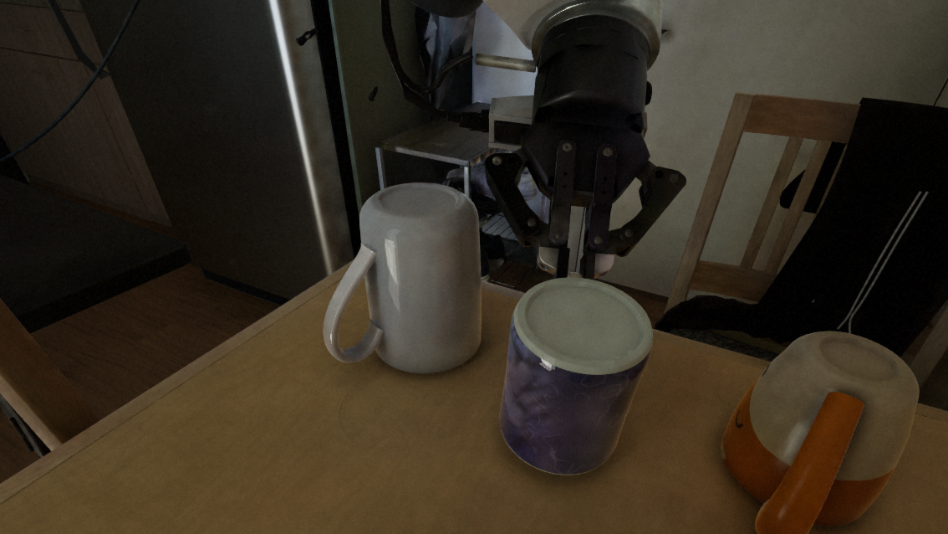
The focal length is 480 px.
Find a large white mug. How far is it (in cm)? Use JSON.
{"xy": [422, 223], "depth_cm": 30.1}
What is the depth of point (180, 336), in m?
1.620
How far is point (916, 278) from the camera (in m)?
0.815
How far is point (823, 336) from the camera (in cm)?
27.0
